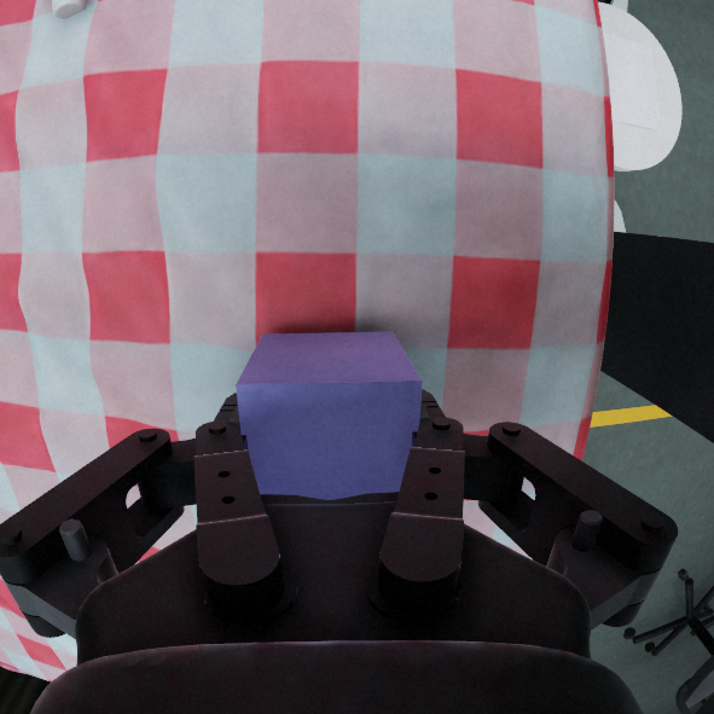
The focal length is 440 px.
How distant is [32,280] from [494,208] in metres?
0.213

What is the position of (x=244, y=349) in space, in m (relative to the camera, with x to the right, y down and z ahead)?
(-0.046, -0.003, 0.176)

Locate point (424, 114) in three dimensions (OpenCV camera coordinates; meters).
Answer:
(0.029, -0.098, 0.156)

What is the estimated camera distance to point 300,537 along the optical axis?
74 millimetres

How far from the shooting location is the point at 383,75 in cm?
15.0

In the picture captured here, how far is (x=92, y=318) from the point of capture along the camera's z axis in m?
0.171

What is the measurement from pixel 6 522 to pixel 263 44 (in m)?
0.184

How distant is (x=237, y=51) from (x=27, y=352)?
0.578 feet

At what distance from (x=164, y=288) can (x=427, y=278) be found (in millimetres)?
112

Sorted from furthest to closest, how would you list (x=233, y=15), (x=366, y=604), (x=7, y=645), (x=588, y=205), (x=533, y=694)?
1. (x=7, y=645)
2. (x=588, y=205)
3. (x=233, y=15)
4. (x=366, y=604)
5. (x=533, y=694)

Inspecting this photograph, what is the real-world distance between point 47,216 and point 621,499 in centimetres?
23.2

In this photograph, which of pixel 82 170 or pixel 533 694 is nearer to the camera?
pixel 533 694

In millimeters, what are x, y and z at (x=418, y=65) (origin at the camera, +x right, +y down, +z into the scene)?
(27, -119, 150)

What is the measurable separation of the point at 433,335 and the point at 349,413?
0.080m

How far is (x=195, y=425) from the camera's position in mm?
187

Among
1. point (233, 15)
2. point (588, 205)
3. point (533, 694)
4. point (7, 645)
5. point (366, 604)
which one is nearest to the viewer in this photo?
point (533, 694)

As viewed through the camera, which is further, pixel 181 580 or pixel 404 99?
pixel 404 99

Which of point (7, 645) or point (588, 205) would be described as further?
point (7, 645)

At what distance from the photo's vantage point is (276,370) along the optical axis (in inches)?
4.94

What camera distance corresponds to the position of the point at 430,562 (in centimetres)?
5.7

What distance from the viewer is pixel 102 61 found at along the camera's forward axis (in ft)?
0.432

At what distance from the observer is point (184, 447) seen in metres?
0.111

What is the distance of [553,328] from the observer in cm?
19.0
